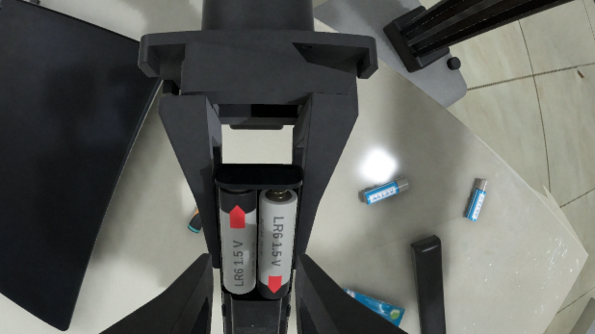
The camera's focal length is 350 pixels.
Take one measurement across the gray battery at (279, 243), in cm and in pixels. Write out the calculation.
Actual size: about 1.4 cm
Edge pixels: (258, 243), (293, 244)
Size in the image = sqrt((293 - 258)^2 + (244 - 243)^2) = 35 px
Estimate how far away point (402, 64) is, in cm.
89.6
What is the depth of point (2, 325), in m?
0.392
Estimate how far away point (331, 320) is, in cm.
6.7
